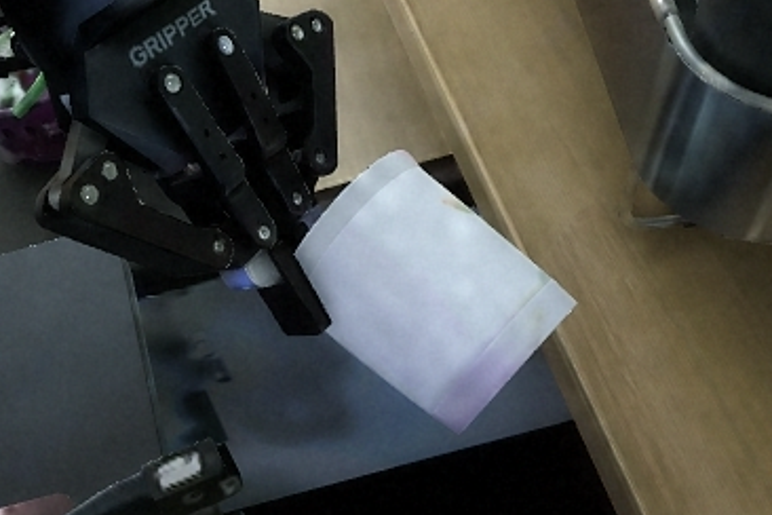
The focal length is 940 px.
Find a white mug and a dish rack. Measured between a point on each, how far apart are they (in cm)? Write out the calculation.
White mug: at (479, 326), depth ≈ 30.6 cm
Dish rack: at (711, 125), depth ≈ 30.8 cm
Offset across the image ≈ 10.1 cm
Depth offset = 30.8 - 30.6 = 0.2 cm
Straight-line distance = sqrt(offset across the image^2 + depth offset^2) = sqrt(10.1^2 + 0.2^2) = 10.1 cm
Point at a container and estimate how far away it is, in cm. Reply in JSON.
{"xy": [28, 112], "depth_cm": 69.5}
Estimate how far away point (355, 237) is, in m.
0.317
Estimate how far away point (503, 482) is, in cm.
115.1
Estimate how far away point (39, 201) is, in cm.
29.0
